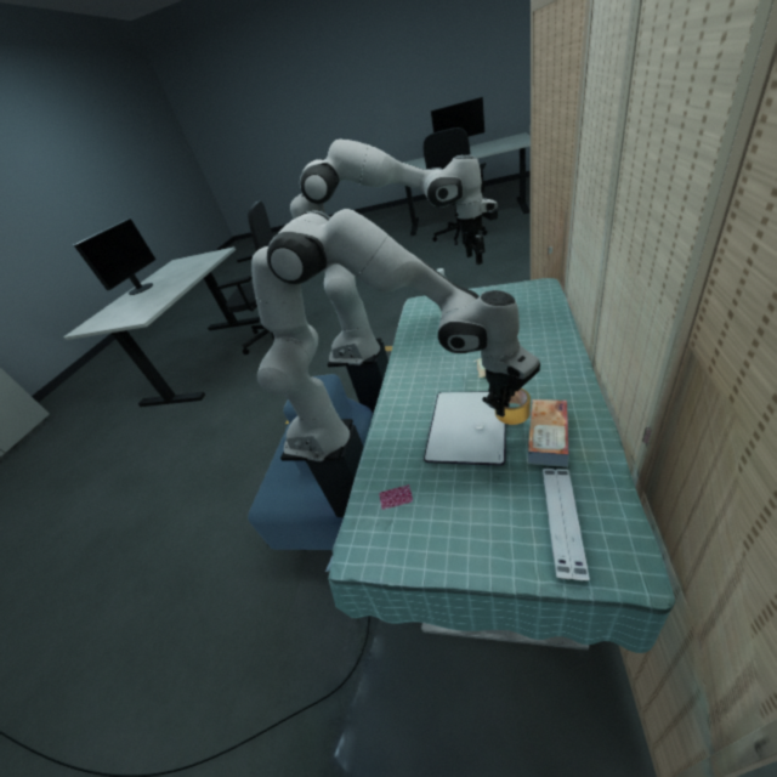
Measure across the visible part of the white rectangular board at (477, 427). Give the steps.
Real size ≈ 22.3 cm
Endpoints: (431, 426), (506, 429)
Size in pixels = √((506 - 431)² + (429 - 426)²) = 75 px
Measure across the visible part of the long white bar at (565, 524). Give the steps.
Real size ≈ 6.4 cm
Endpoints: (550, 527), (578, 522)
Size in pixels = √((578 - 550)² + (527 - 522)²) = 28 px
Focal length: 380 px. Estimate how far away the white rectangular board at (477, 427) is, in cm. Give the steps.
Depth = focal length · real size / size in pixels = 380 · 22.3 / 75 = 113.0 cm
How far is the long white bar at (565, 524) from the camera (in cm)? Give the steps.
Depth = focal length · real size / size in pixels = 380 · 6.4 / 28 = 86.9 cm
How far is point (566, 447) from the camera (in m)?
0.965
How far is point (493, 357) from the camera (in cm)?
86.7
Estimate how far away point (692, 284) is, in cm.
62.9
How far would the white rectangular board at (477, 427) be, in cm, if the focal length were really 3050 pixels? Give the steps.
Depth = focal length · real size / size in pixels = 3050 · 22.3 / 75 = 906.9 cm
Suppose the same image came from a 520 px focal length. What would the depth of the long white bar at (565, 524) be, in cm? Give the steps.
Depth = focal length · real size / size in pixels = 520 · 6.4 / 28 = 118.9 cm
